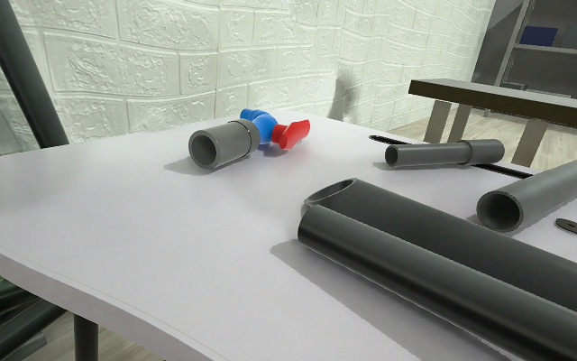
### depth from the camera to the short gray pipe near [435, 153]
around 31.7 cm

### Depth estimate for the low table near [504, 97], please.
around 92.1 cm

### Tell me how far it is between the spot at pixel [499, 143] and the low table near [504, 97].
around 71.2 cm

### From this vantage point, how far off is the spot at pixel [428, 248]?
around 16.2 cm

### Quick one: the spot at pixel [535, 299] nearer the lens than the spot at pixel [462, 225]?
yes

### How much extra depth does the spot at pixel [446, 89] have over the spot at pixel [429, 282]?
around 87.9 cm

